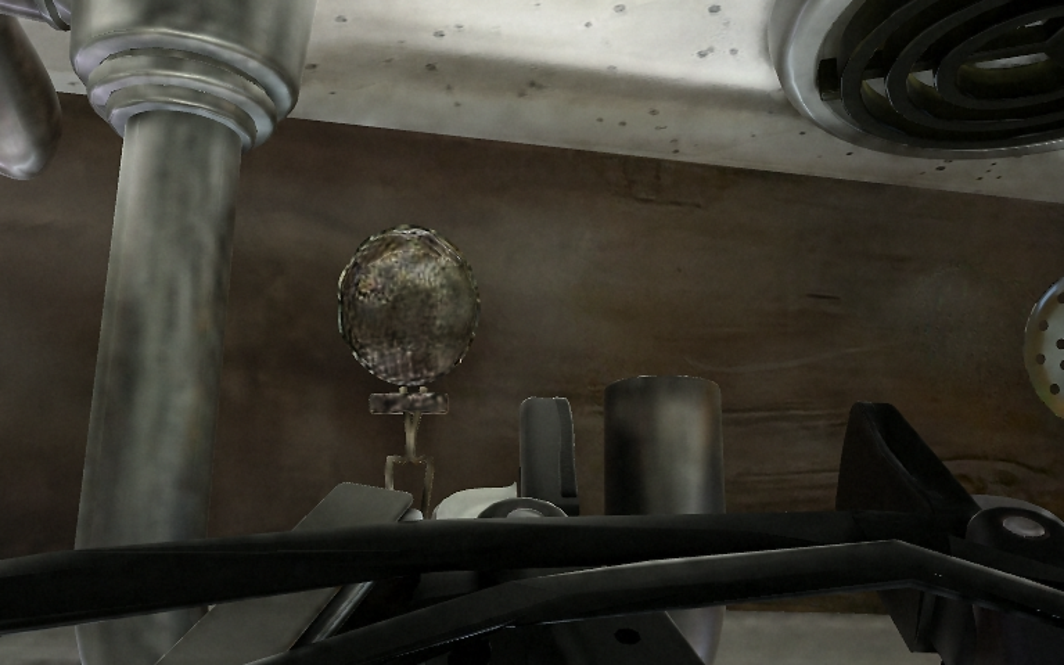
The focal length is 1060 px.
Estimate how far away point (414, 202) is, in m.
0.33
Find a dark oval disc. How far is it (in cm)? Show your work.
Location: (435, 304)
Edge pixels: (409, 224), (409, 384)
Size in pixels = 384 - 224 = 160 px
Physical size: about 4.0 cm
Distance = focal length * physical size / size in pixels = 1060 * 4.0 / 160 = 26.5 cm
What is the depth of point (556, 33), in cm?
28.5
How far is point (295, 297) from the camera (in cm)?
31.4
